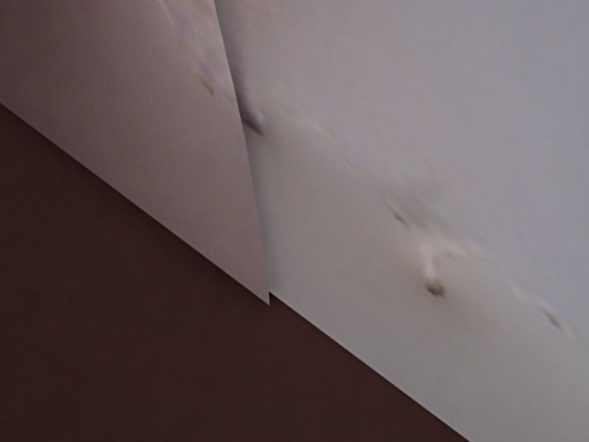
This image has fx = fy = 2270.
**Question:** How far from the camera would you say point (142, 35) is? Answer in centimetres.
**Answer:** Measured from the camera, point (142, 35) is 29.6 cm away.

**Question:** How far from the camera would you say point (37, 104) is? Answer in centimetres.
**Answer:** Measured from the camera, point (37, 104) is 33.4 cm away.

**Question:** How far from the camera would you say point (33, 77) is? Answer in centimetres.
**Answer:** Measured from the camera, point (33, 77) is 32.8 cm away.

**Question:** How far from the camera would you say point (196, 232) is? Answer in centimetres.
**Answer:** Measured from the camera, point (196, 232) is 32.8 cm away.

**Question:** How far from the camera would you say point (8, 39) is? Answer in centimetres.
**Answer:** Measured from the camera, point (8, 39) is 32.5 cm away.

